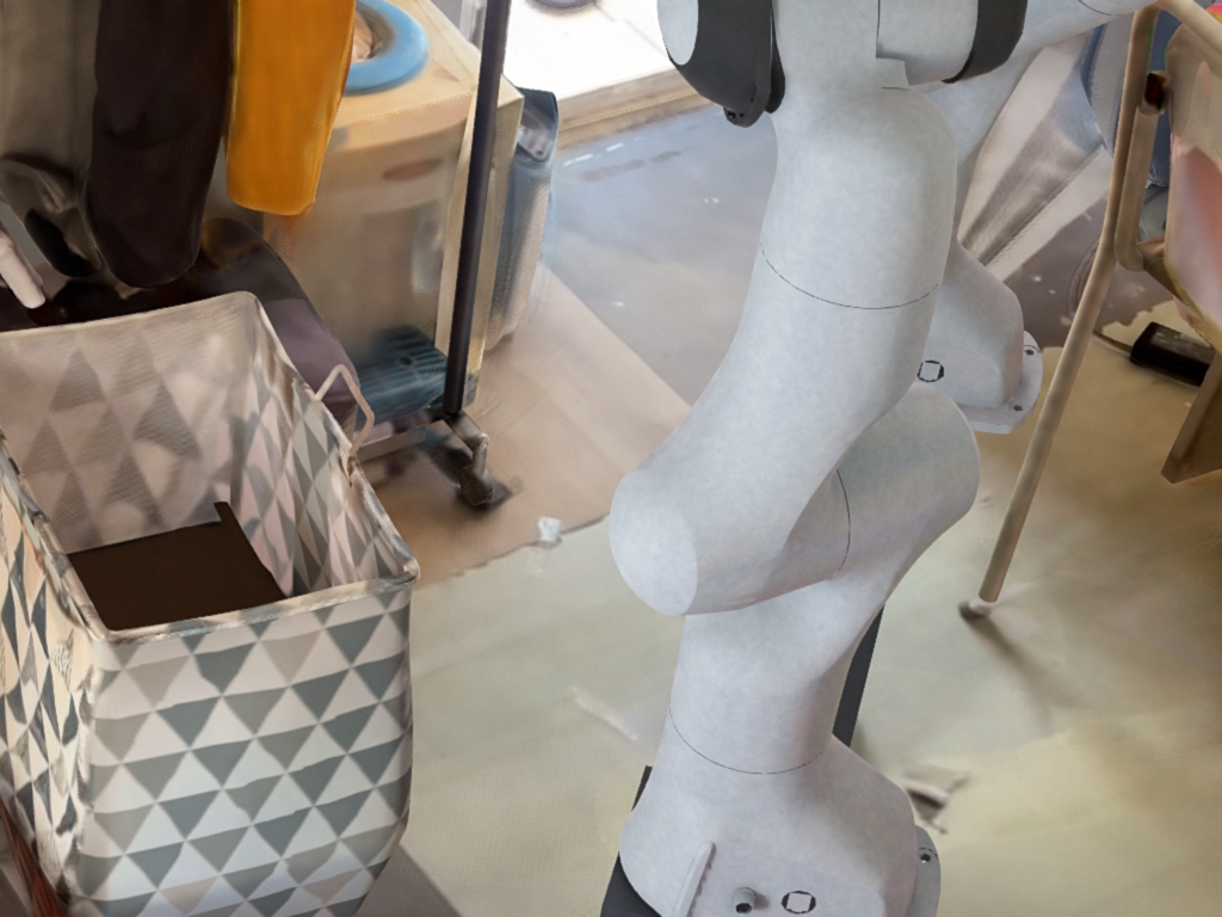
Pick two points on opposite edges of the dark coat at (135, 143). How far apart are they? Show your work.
Actual span: about 12.6 cm
Edges: (72, 143), (219, 144)
Apparent span = sqrt((219 - 72)^2 + (144 - 143)^2) = 147 px
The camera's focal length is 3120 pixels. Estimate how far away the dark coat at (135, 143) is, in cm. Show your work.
Distance from the camera = focal length * actual span / apparent span = 3120 * 12.6 / 147 = 267.4 cm
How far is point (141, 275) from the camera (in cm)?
261.0
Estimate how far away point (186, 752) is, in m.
2.261
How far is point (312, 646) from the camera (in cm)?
224.7
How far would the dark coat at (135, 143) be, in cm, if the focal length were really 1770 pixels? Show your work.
Distance from the camera = focal length * actual span / apparent span = 1770 * 12.6 / 147 = 151.7 cm
